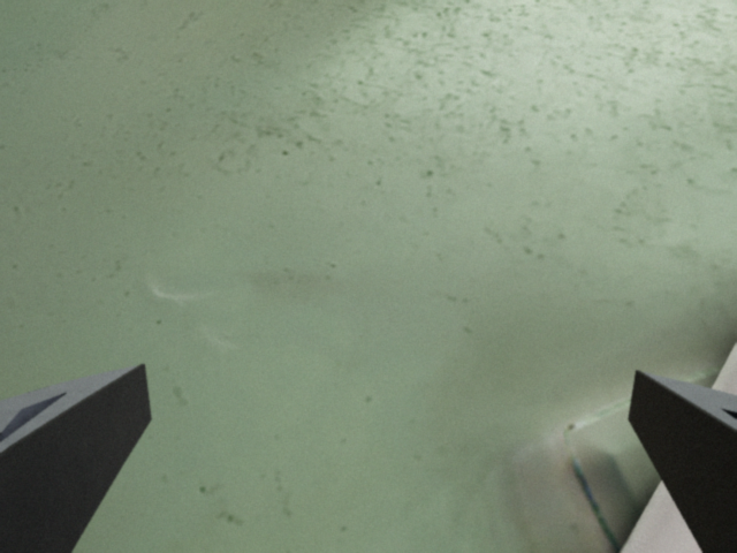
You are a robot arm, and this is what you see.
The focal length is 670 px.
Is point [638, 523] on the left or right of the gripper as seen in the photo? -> right
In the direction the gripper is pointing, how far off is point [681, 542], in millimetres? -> around 88 mm
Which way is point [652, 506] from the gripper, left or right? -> right
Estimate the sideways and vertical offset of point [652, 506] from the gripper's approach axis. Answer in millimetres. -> 108 mm right, 110 mm down
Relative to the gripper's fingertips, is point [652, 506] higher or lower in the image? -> lower
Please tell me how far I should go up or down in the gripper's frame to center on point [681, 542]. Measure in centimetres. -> 10.5 cm down
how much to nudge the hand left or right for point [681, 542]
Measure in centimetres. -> 10.8 cm right
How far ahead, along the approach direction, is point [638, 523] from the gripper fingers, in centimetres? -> around 11.2 cm
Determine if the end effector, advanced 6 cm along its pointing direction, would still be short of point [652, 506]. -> yes
